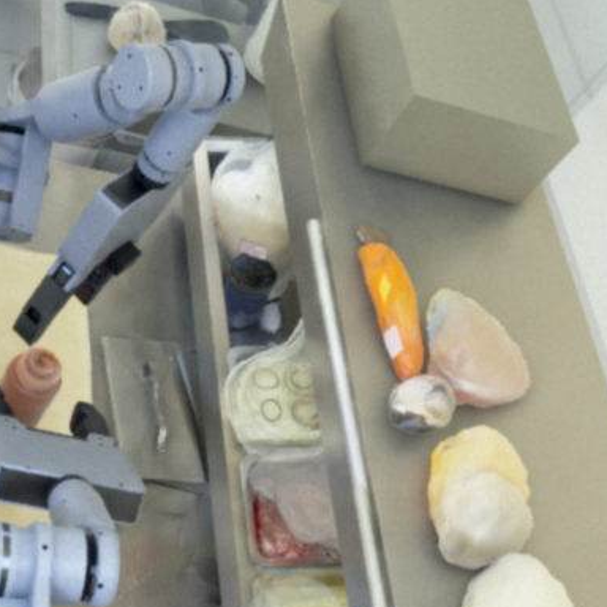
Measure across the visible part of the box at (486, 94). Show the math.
Actual span: about 33.6 cm
Edges: (335, 45), (573, 123)
Span in the image = sqrt((573 - 335)^2 + (123 - 45)^2) = 250 px
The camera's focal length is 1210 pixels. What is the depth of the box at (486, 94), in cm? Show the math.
Depth = focal length * actual span / span in the image = 1210 * 33.6 / 250 = 162.6 cm
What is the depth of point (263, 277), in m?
1.797
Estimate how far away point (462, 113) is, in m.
1.496
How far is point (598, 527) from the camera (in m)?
1.355
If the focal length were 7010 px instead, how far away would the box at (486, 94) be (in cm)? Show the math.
Depth = focal length * actual span / span in the image = 7010 * 33.6 / 250 = 942.1 cm
